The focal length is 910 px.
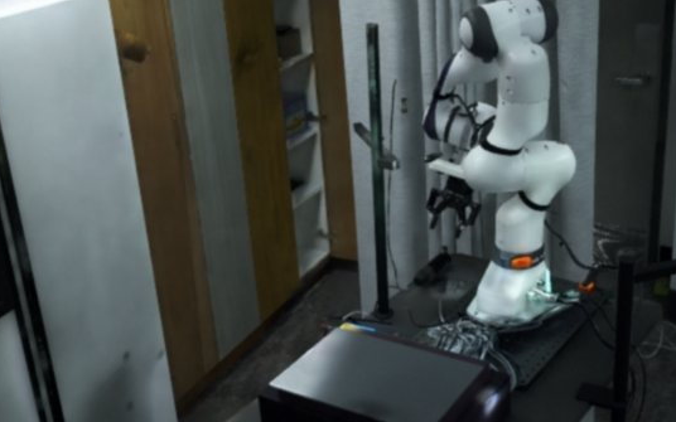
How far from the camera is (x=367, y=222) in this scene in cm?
288.2

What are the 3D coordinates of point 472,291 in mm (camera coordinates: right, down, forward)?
(336, 202, 2276)

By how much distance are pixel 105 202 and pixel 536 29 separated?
4.629 ft

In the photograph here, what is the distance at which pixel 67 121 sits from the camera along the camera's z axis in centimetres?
252.8

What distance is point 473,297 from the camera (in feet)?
7.200

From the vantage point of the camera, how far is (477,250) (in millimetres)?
2733

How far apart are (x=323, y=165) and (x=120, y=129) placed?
63.02 inches

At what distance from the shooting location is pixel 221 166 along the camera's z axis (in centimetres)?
345.8

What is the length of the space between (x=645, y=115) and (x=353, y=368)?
2626 millimetres

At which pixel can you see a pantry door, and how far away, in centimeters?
(259, 66), 359.0 centimeters

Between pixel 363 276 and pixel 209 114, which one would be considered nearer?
pixel 363 276

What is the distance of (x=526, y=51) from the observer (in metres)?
1.871

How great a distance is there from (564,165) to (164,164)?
1588 millimetres

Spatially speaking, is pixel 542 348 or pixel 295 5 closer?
pixel 542 348

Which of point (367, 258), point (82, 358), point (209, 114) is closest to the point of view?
point (82, 358)

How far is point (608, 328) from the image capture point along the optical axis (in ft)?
6.895

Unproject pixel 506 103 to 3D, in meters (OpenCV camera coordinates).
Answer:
(0.361, -0.230, 1.934)

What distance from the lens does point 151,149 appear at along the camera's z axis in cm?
308.6
